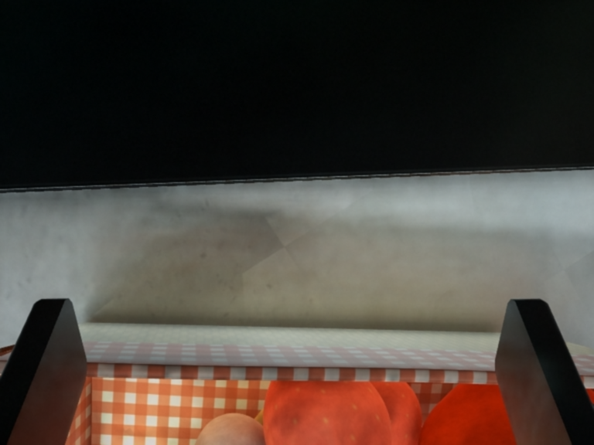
<question>please estimate depth for the spot at x=380, y=202</question>
<answer>32.7 cm</answer>
<question>Which of the two, the spot at x=377, y=139 or the spot at x=544, y=405, is further from the camera?</question>
<answer>the spot at x=377, y=139</answer>
<question>camera to the spot at x=346, y=347 distance pls</question>
<answer>27.8 cm</answer>
